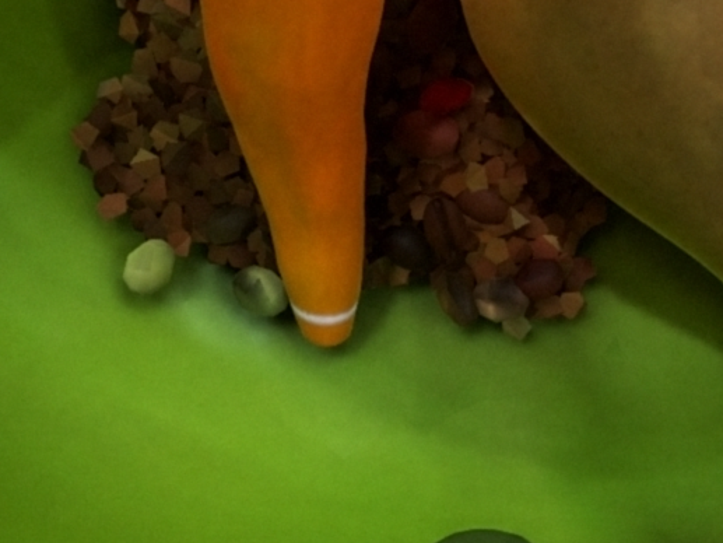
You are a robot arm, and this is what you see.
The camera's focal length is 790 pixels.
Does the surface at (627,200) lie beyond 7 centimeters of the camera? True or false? True.
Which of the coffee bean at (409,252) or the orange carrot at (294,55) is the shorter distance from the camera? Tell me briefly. That would be the orange carrot.
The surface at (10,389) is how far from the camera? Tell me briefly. 12.1 centimeters, roughly.
